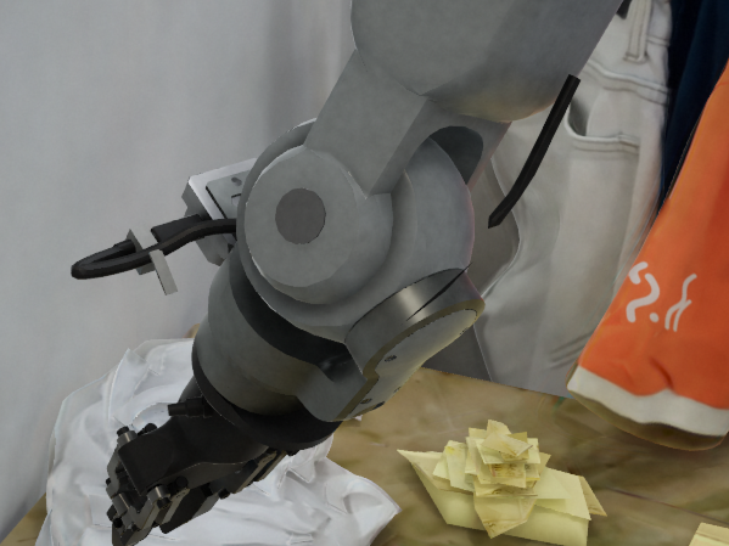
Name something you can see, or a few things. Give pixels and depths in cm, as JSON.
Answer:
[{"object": "orange garment", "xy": [715, 204], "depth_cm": 127.0}]

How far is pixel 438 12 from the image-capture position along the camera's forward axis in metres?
0.793

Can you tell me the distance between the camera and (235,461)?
3.229ft

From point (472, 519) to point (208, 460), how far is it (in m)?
0.330

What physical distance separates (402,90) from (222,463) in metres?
0.256

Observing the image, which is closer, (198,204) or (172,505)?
(198,204)

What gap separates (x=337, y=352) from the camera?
888 mm

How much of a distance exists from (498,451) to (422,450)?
3.35 inches

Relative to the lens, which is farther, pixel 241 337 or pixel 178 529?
pixel 178 529

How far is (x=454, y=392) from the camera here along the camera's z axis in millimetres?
1422

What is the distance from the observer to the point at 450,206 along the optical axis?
0.834 meters

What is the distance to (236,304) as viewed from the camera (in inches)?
34.63

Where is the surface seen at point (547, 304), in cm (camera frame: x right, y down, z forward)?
(12.8, 2.2, 146.6)

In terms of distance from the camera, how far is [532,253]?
151.8 centimetres

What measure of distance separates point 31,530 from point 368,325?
503 mm

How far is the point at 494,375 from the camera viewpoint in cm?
160.6

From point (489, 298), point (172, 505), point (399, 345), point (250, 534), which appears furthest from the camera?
point (489, 298)

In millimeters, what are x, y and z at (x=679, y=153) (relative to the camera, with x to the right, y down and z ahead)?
(199, -75, 1320)
